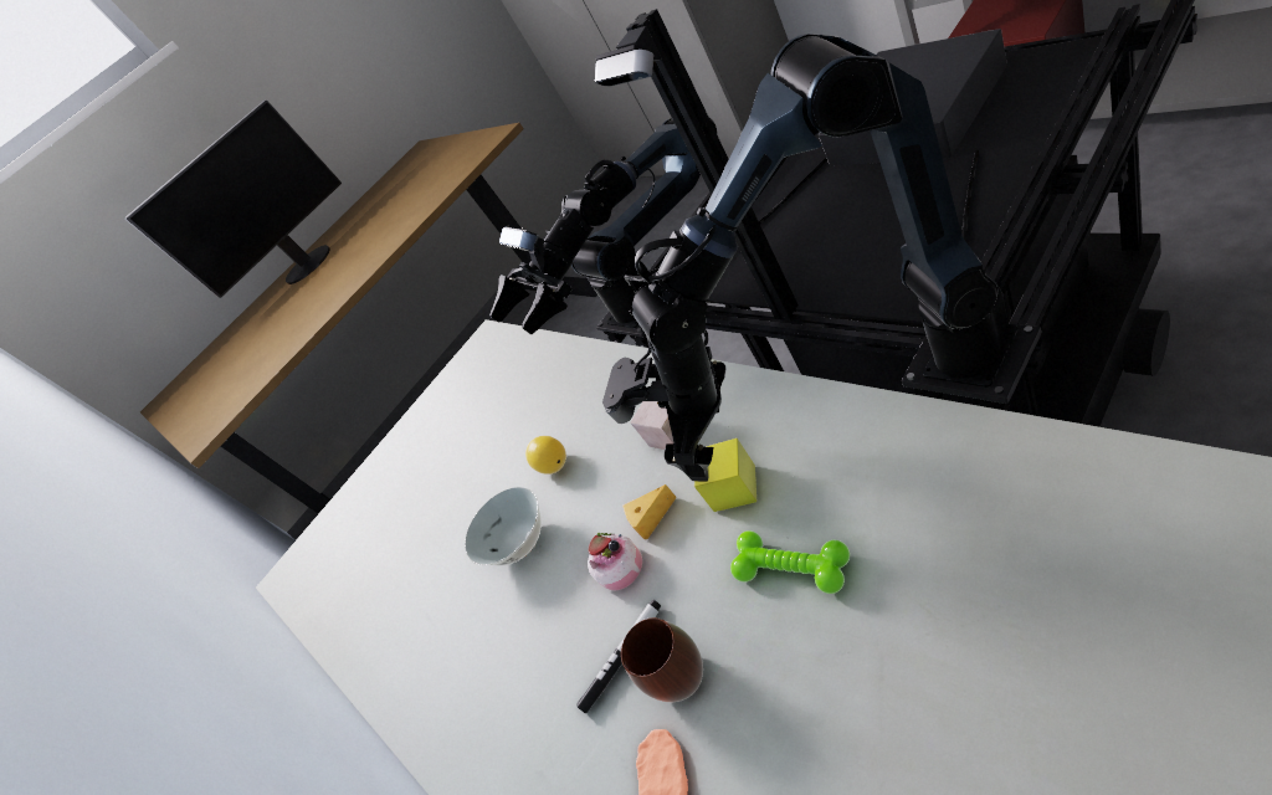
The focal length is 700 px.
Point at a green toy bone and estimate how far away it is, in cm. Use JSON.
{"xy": [748, 545], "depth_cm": 81.3}
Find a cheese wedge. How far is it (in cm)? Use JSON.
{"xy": [640, 518], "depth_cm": 91.5}
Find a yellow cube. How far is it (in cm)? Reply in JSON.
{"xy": [735, 491], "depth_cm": 86.7}
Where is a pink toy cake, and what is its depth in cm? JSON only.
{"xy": [616, 562], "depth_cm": 88.2}
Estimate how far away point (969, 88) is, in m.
1.167
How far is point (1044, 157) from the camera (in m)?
1.023
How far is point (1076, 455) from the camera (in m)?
0.722
